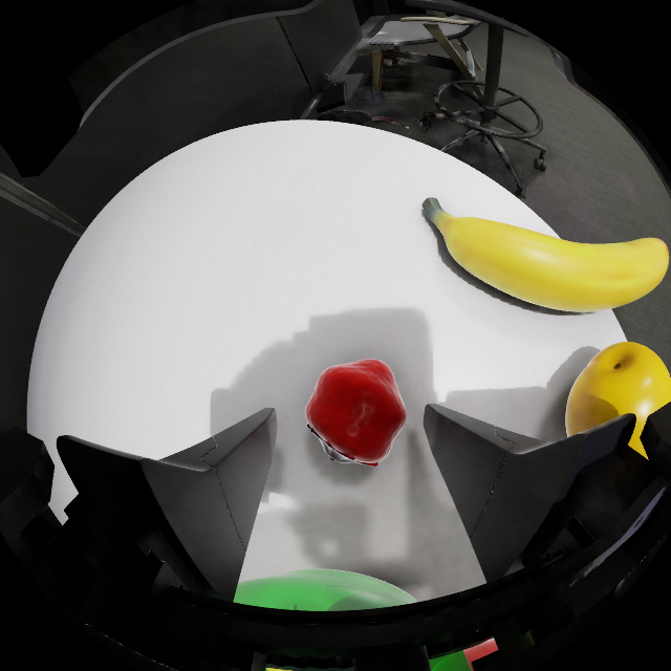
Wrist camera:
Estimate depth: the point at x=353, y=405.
It's 8.9 cm away.
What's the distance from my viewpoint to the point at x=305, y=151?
The point at x=305, y=151 sits about 18.3 cm away.
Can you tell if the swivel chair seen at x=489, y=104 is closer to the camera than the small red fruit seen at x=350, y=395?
No
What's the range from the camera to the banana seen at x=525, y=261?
Depth: 9.2 cm.
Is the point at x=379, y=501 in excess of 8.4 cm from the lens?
Yes
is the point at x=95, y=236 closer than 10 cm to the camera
No
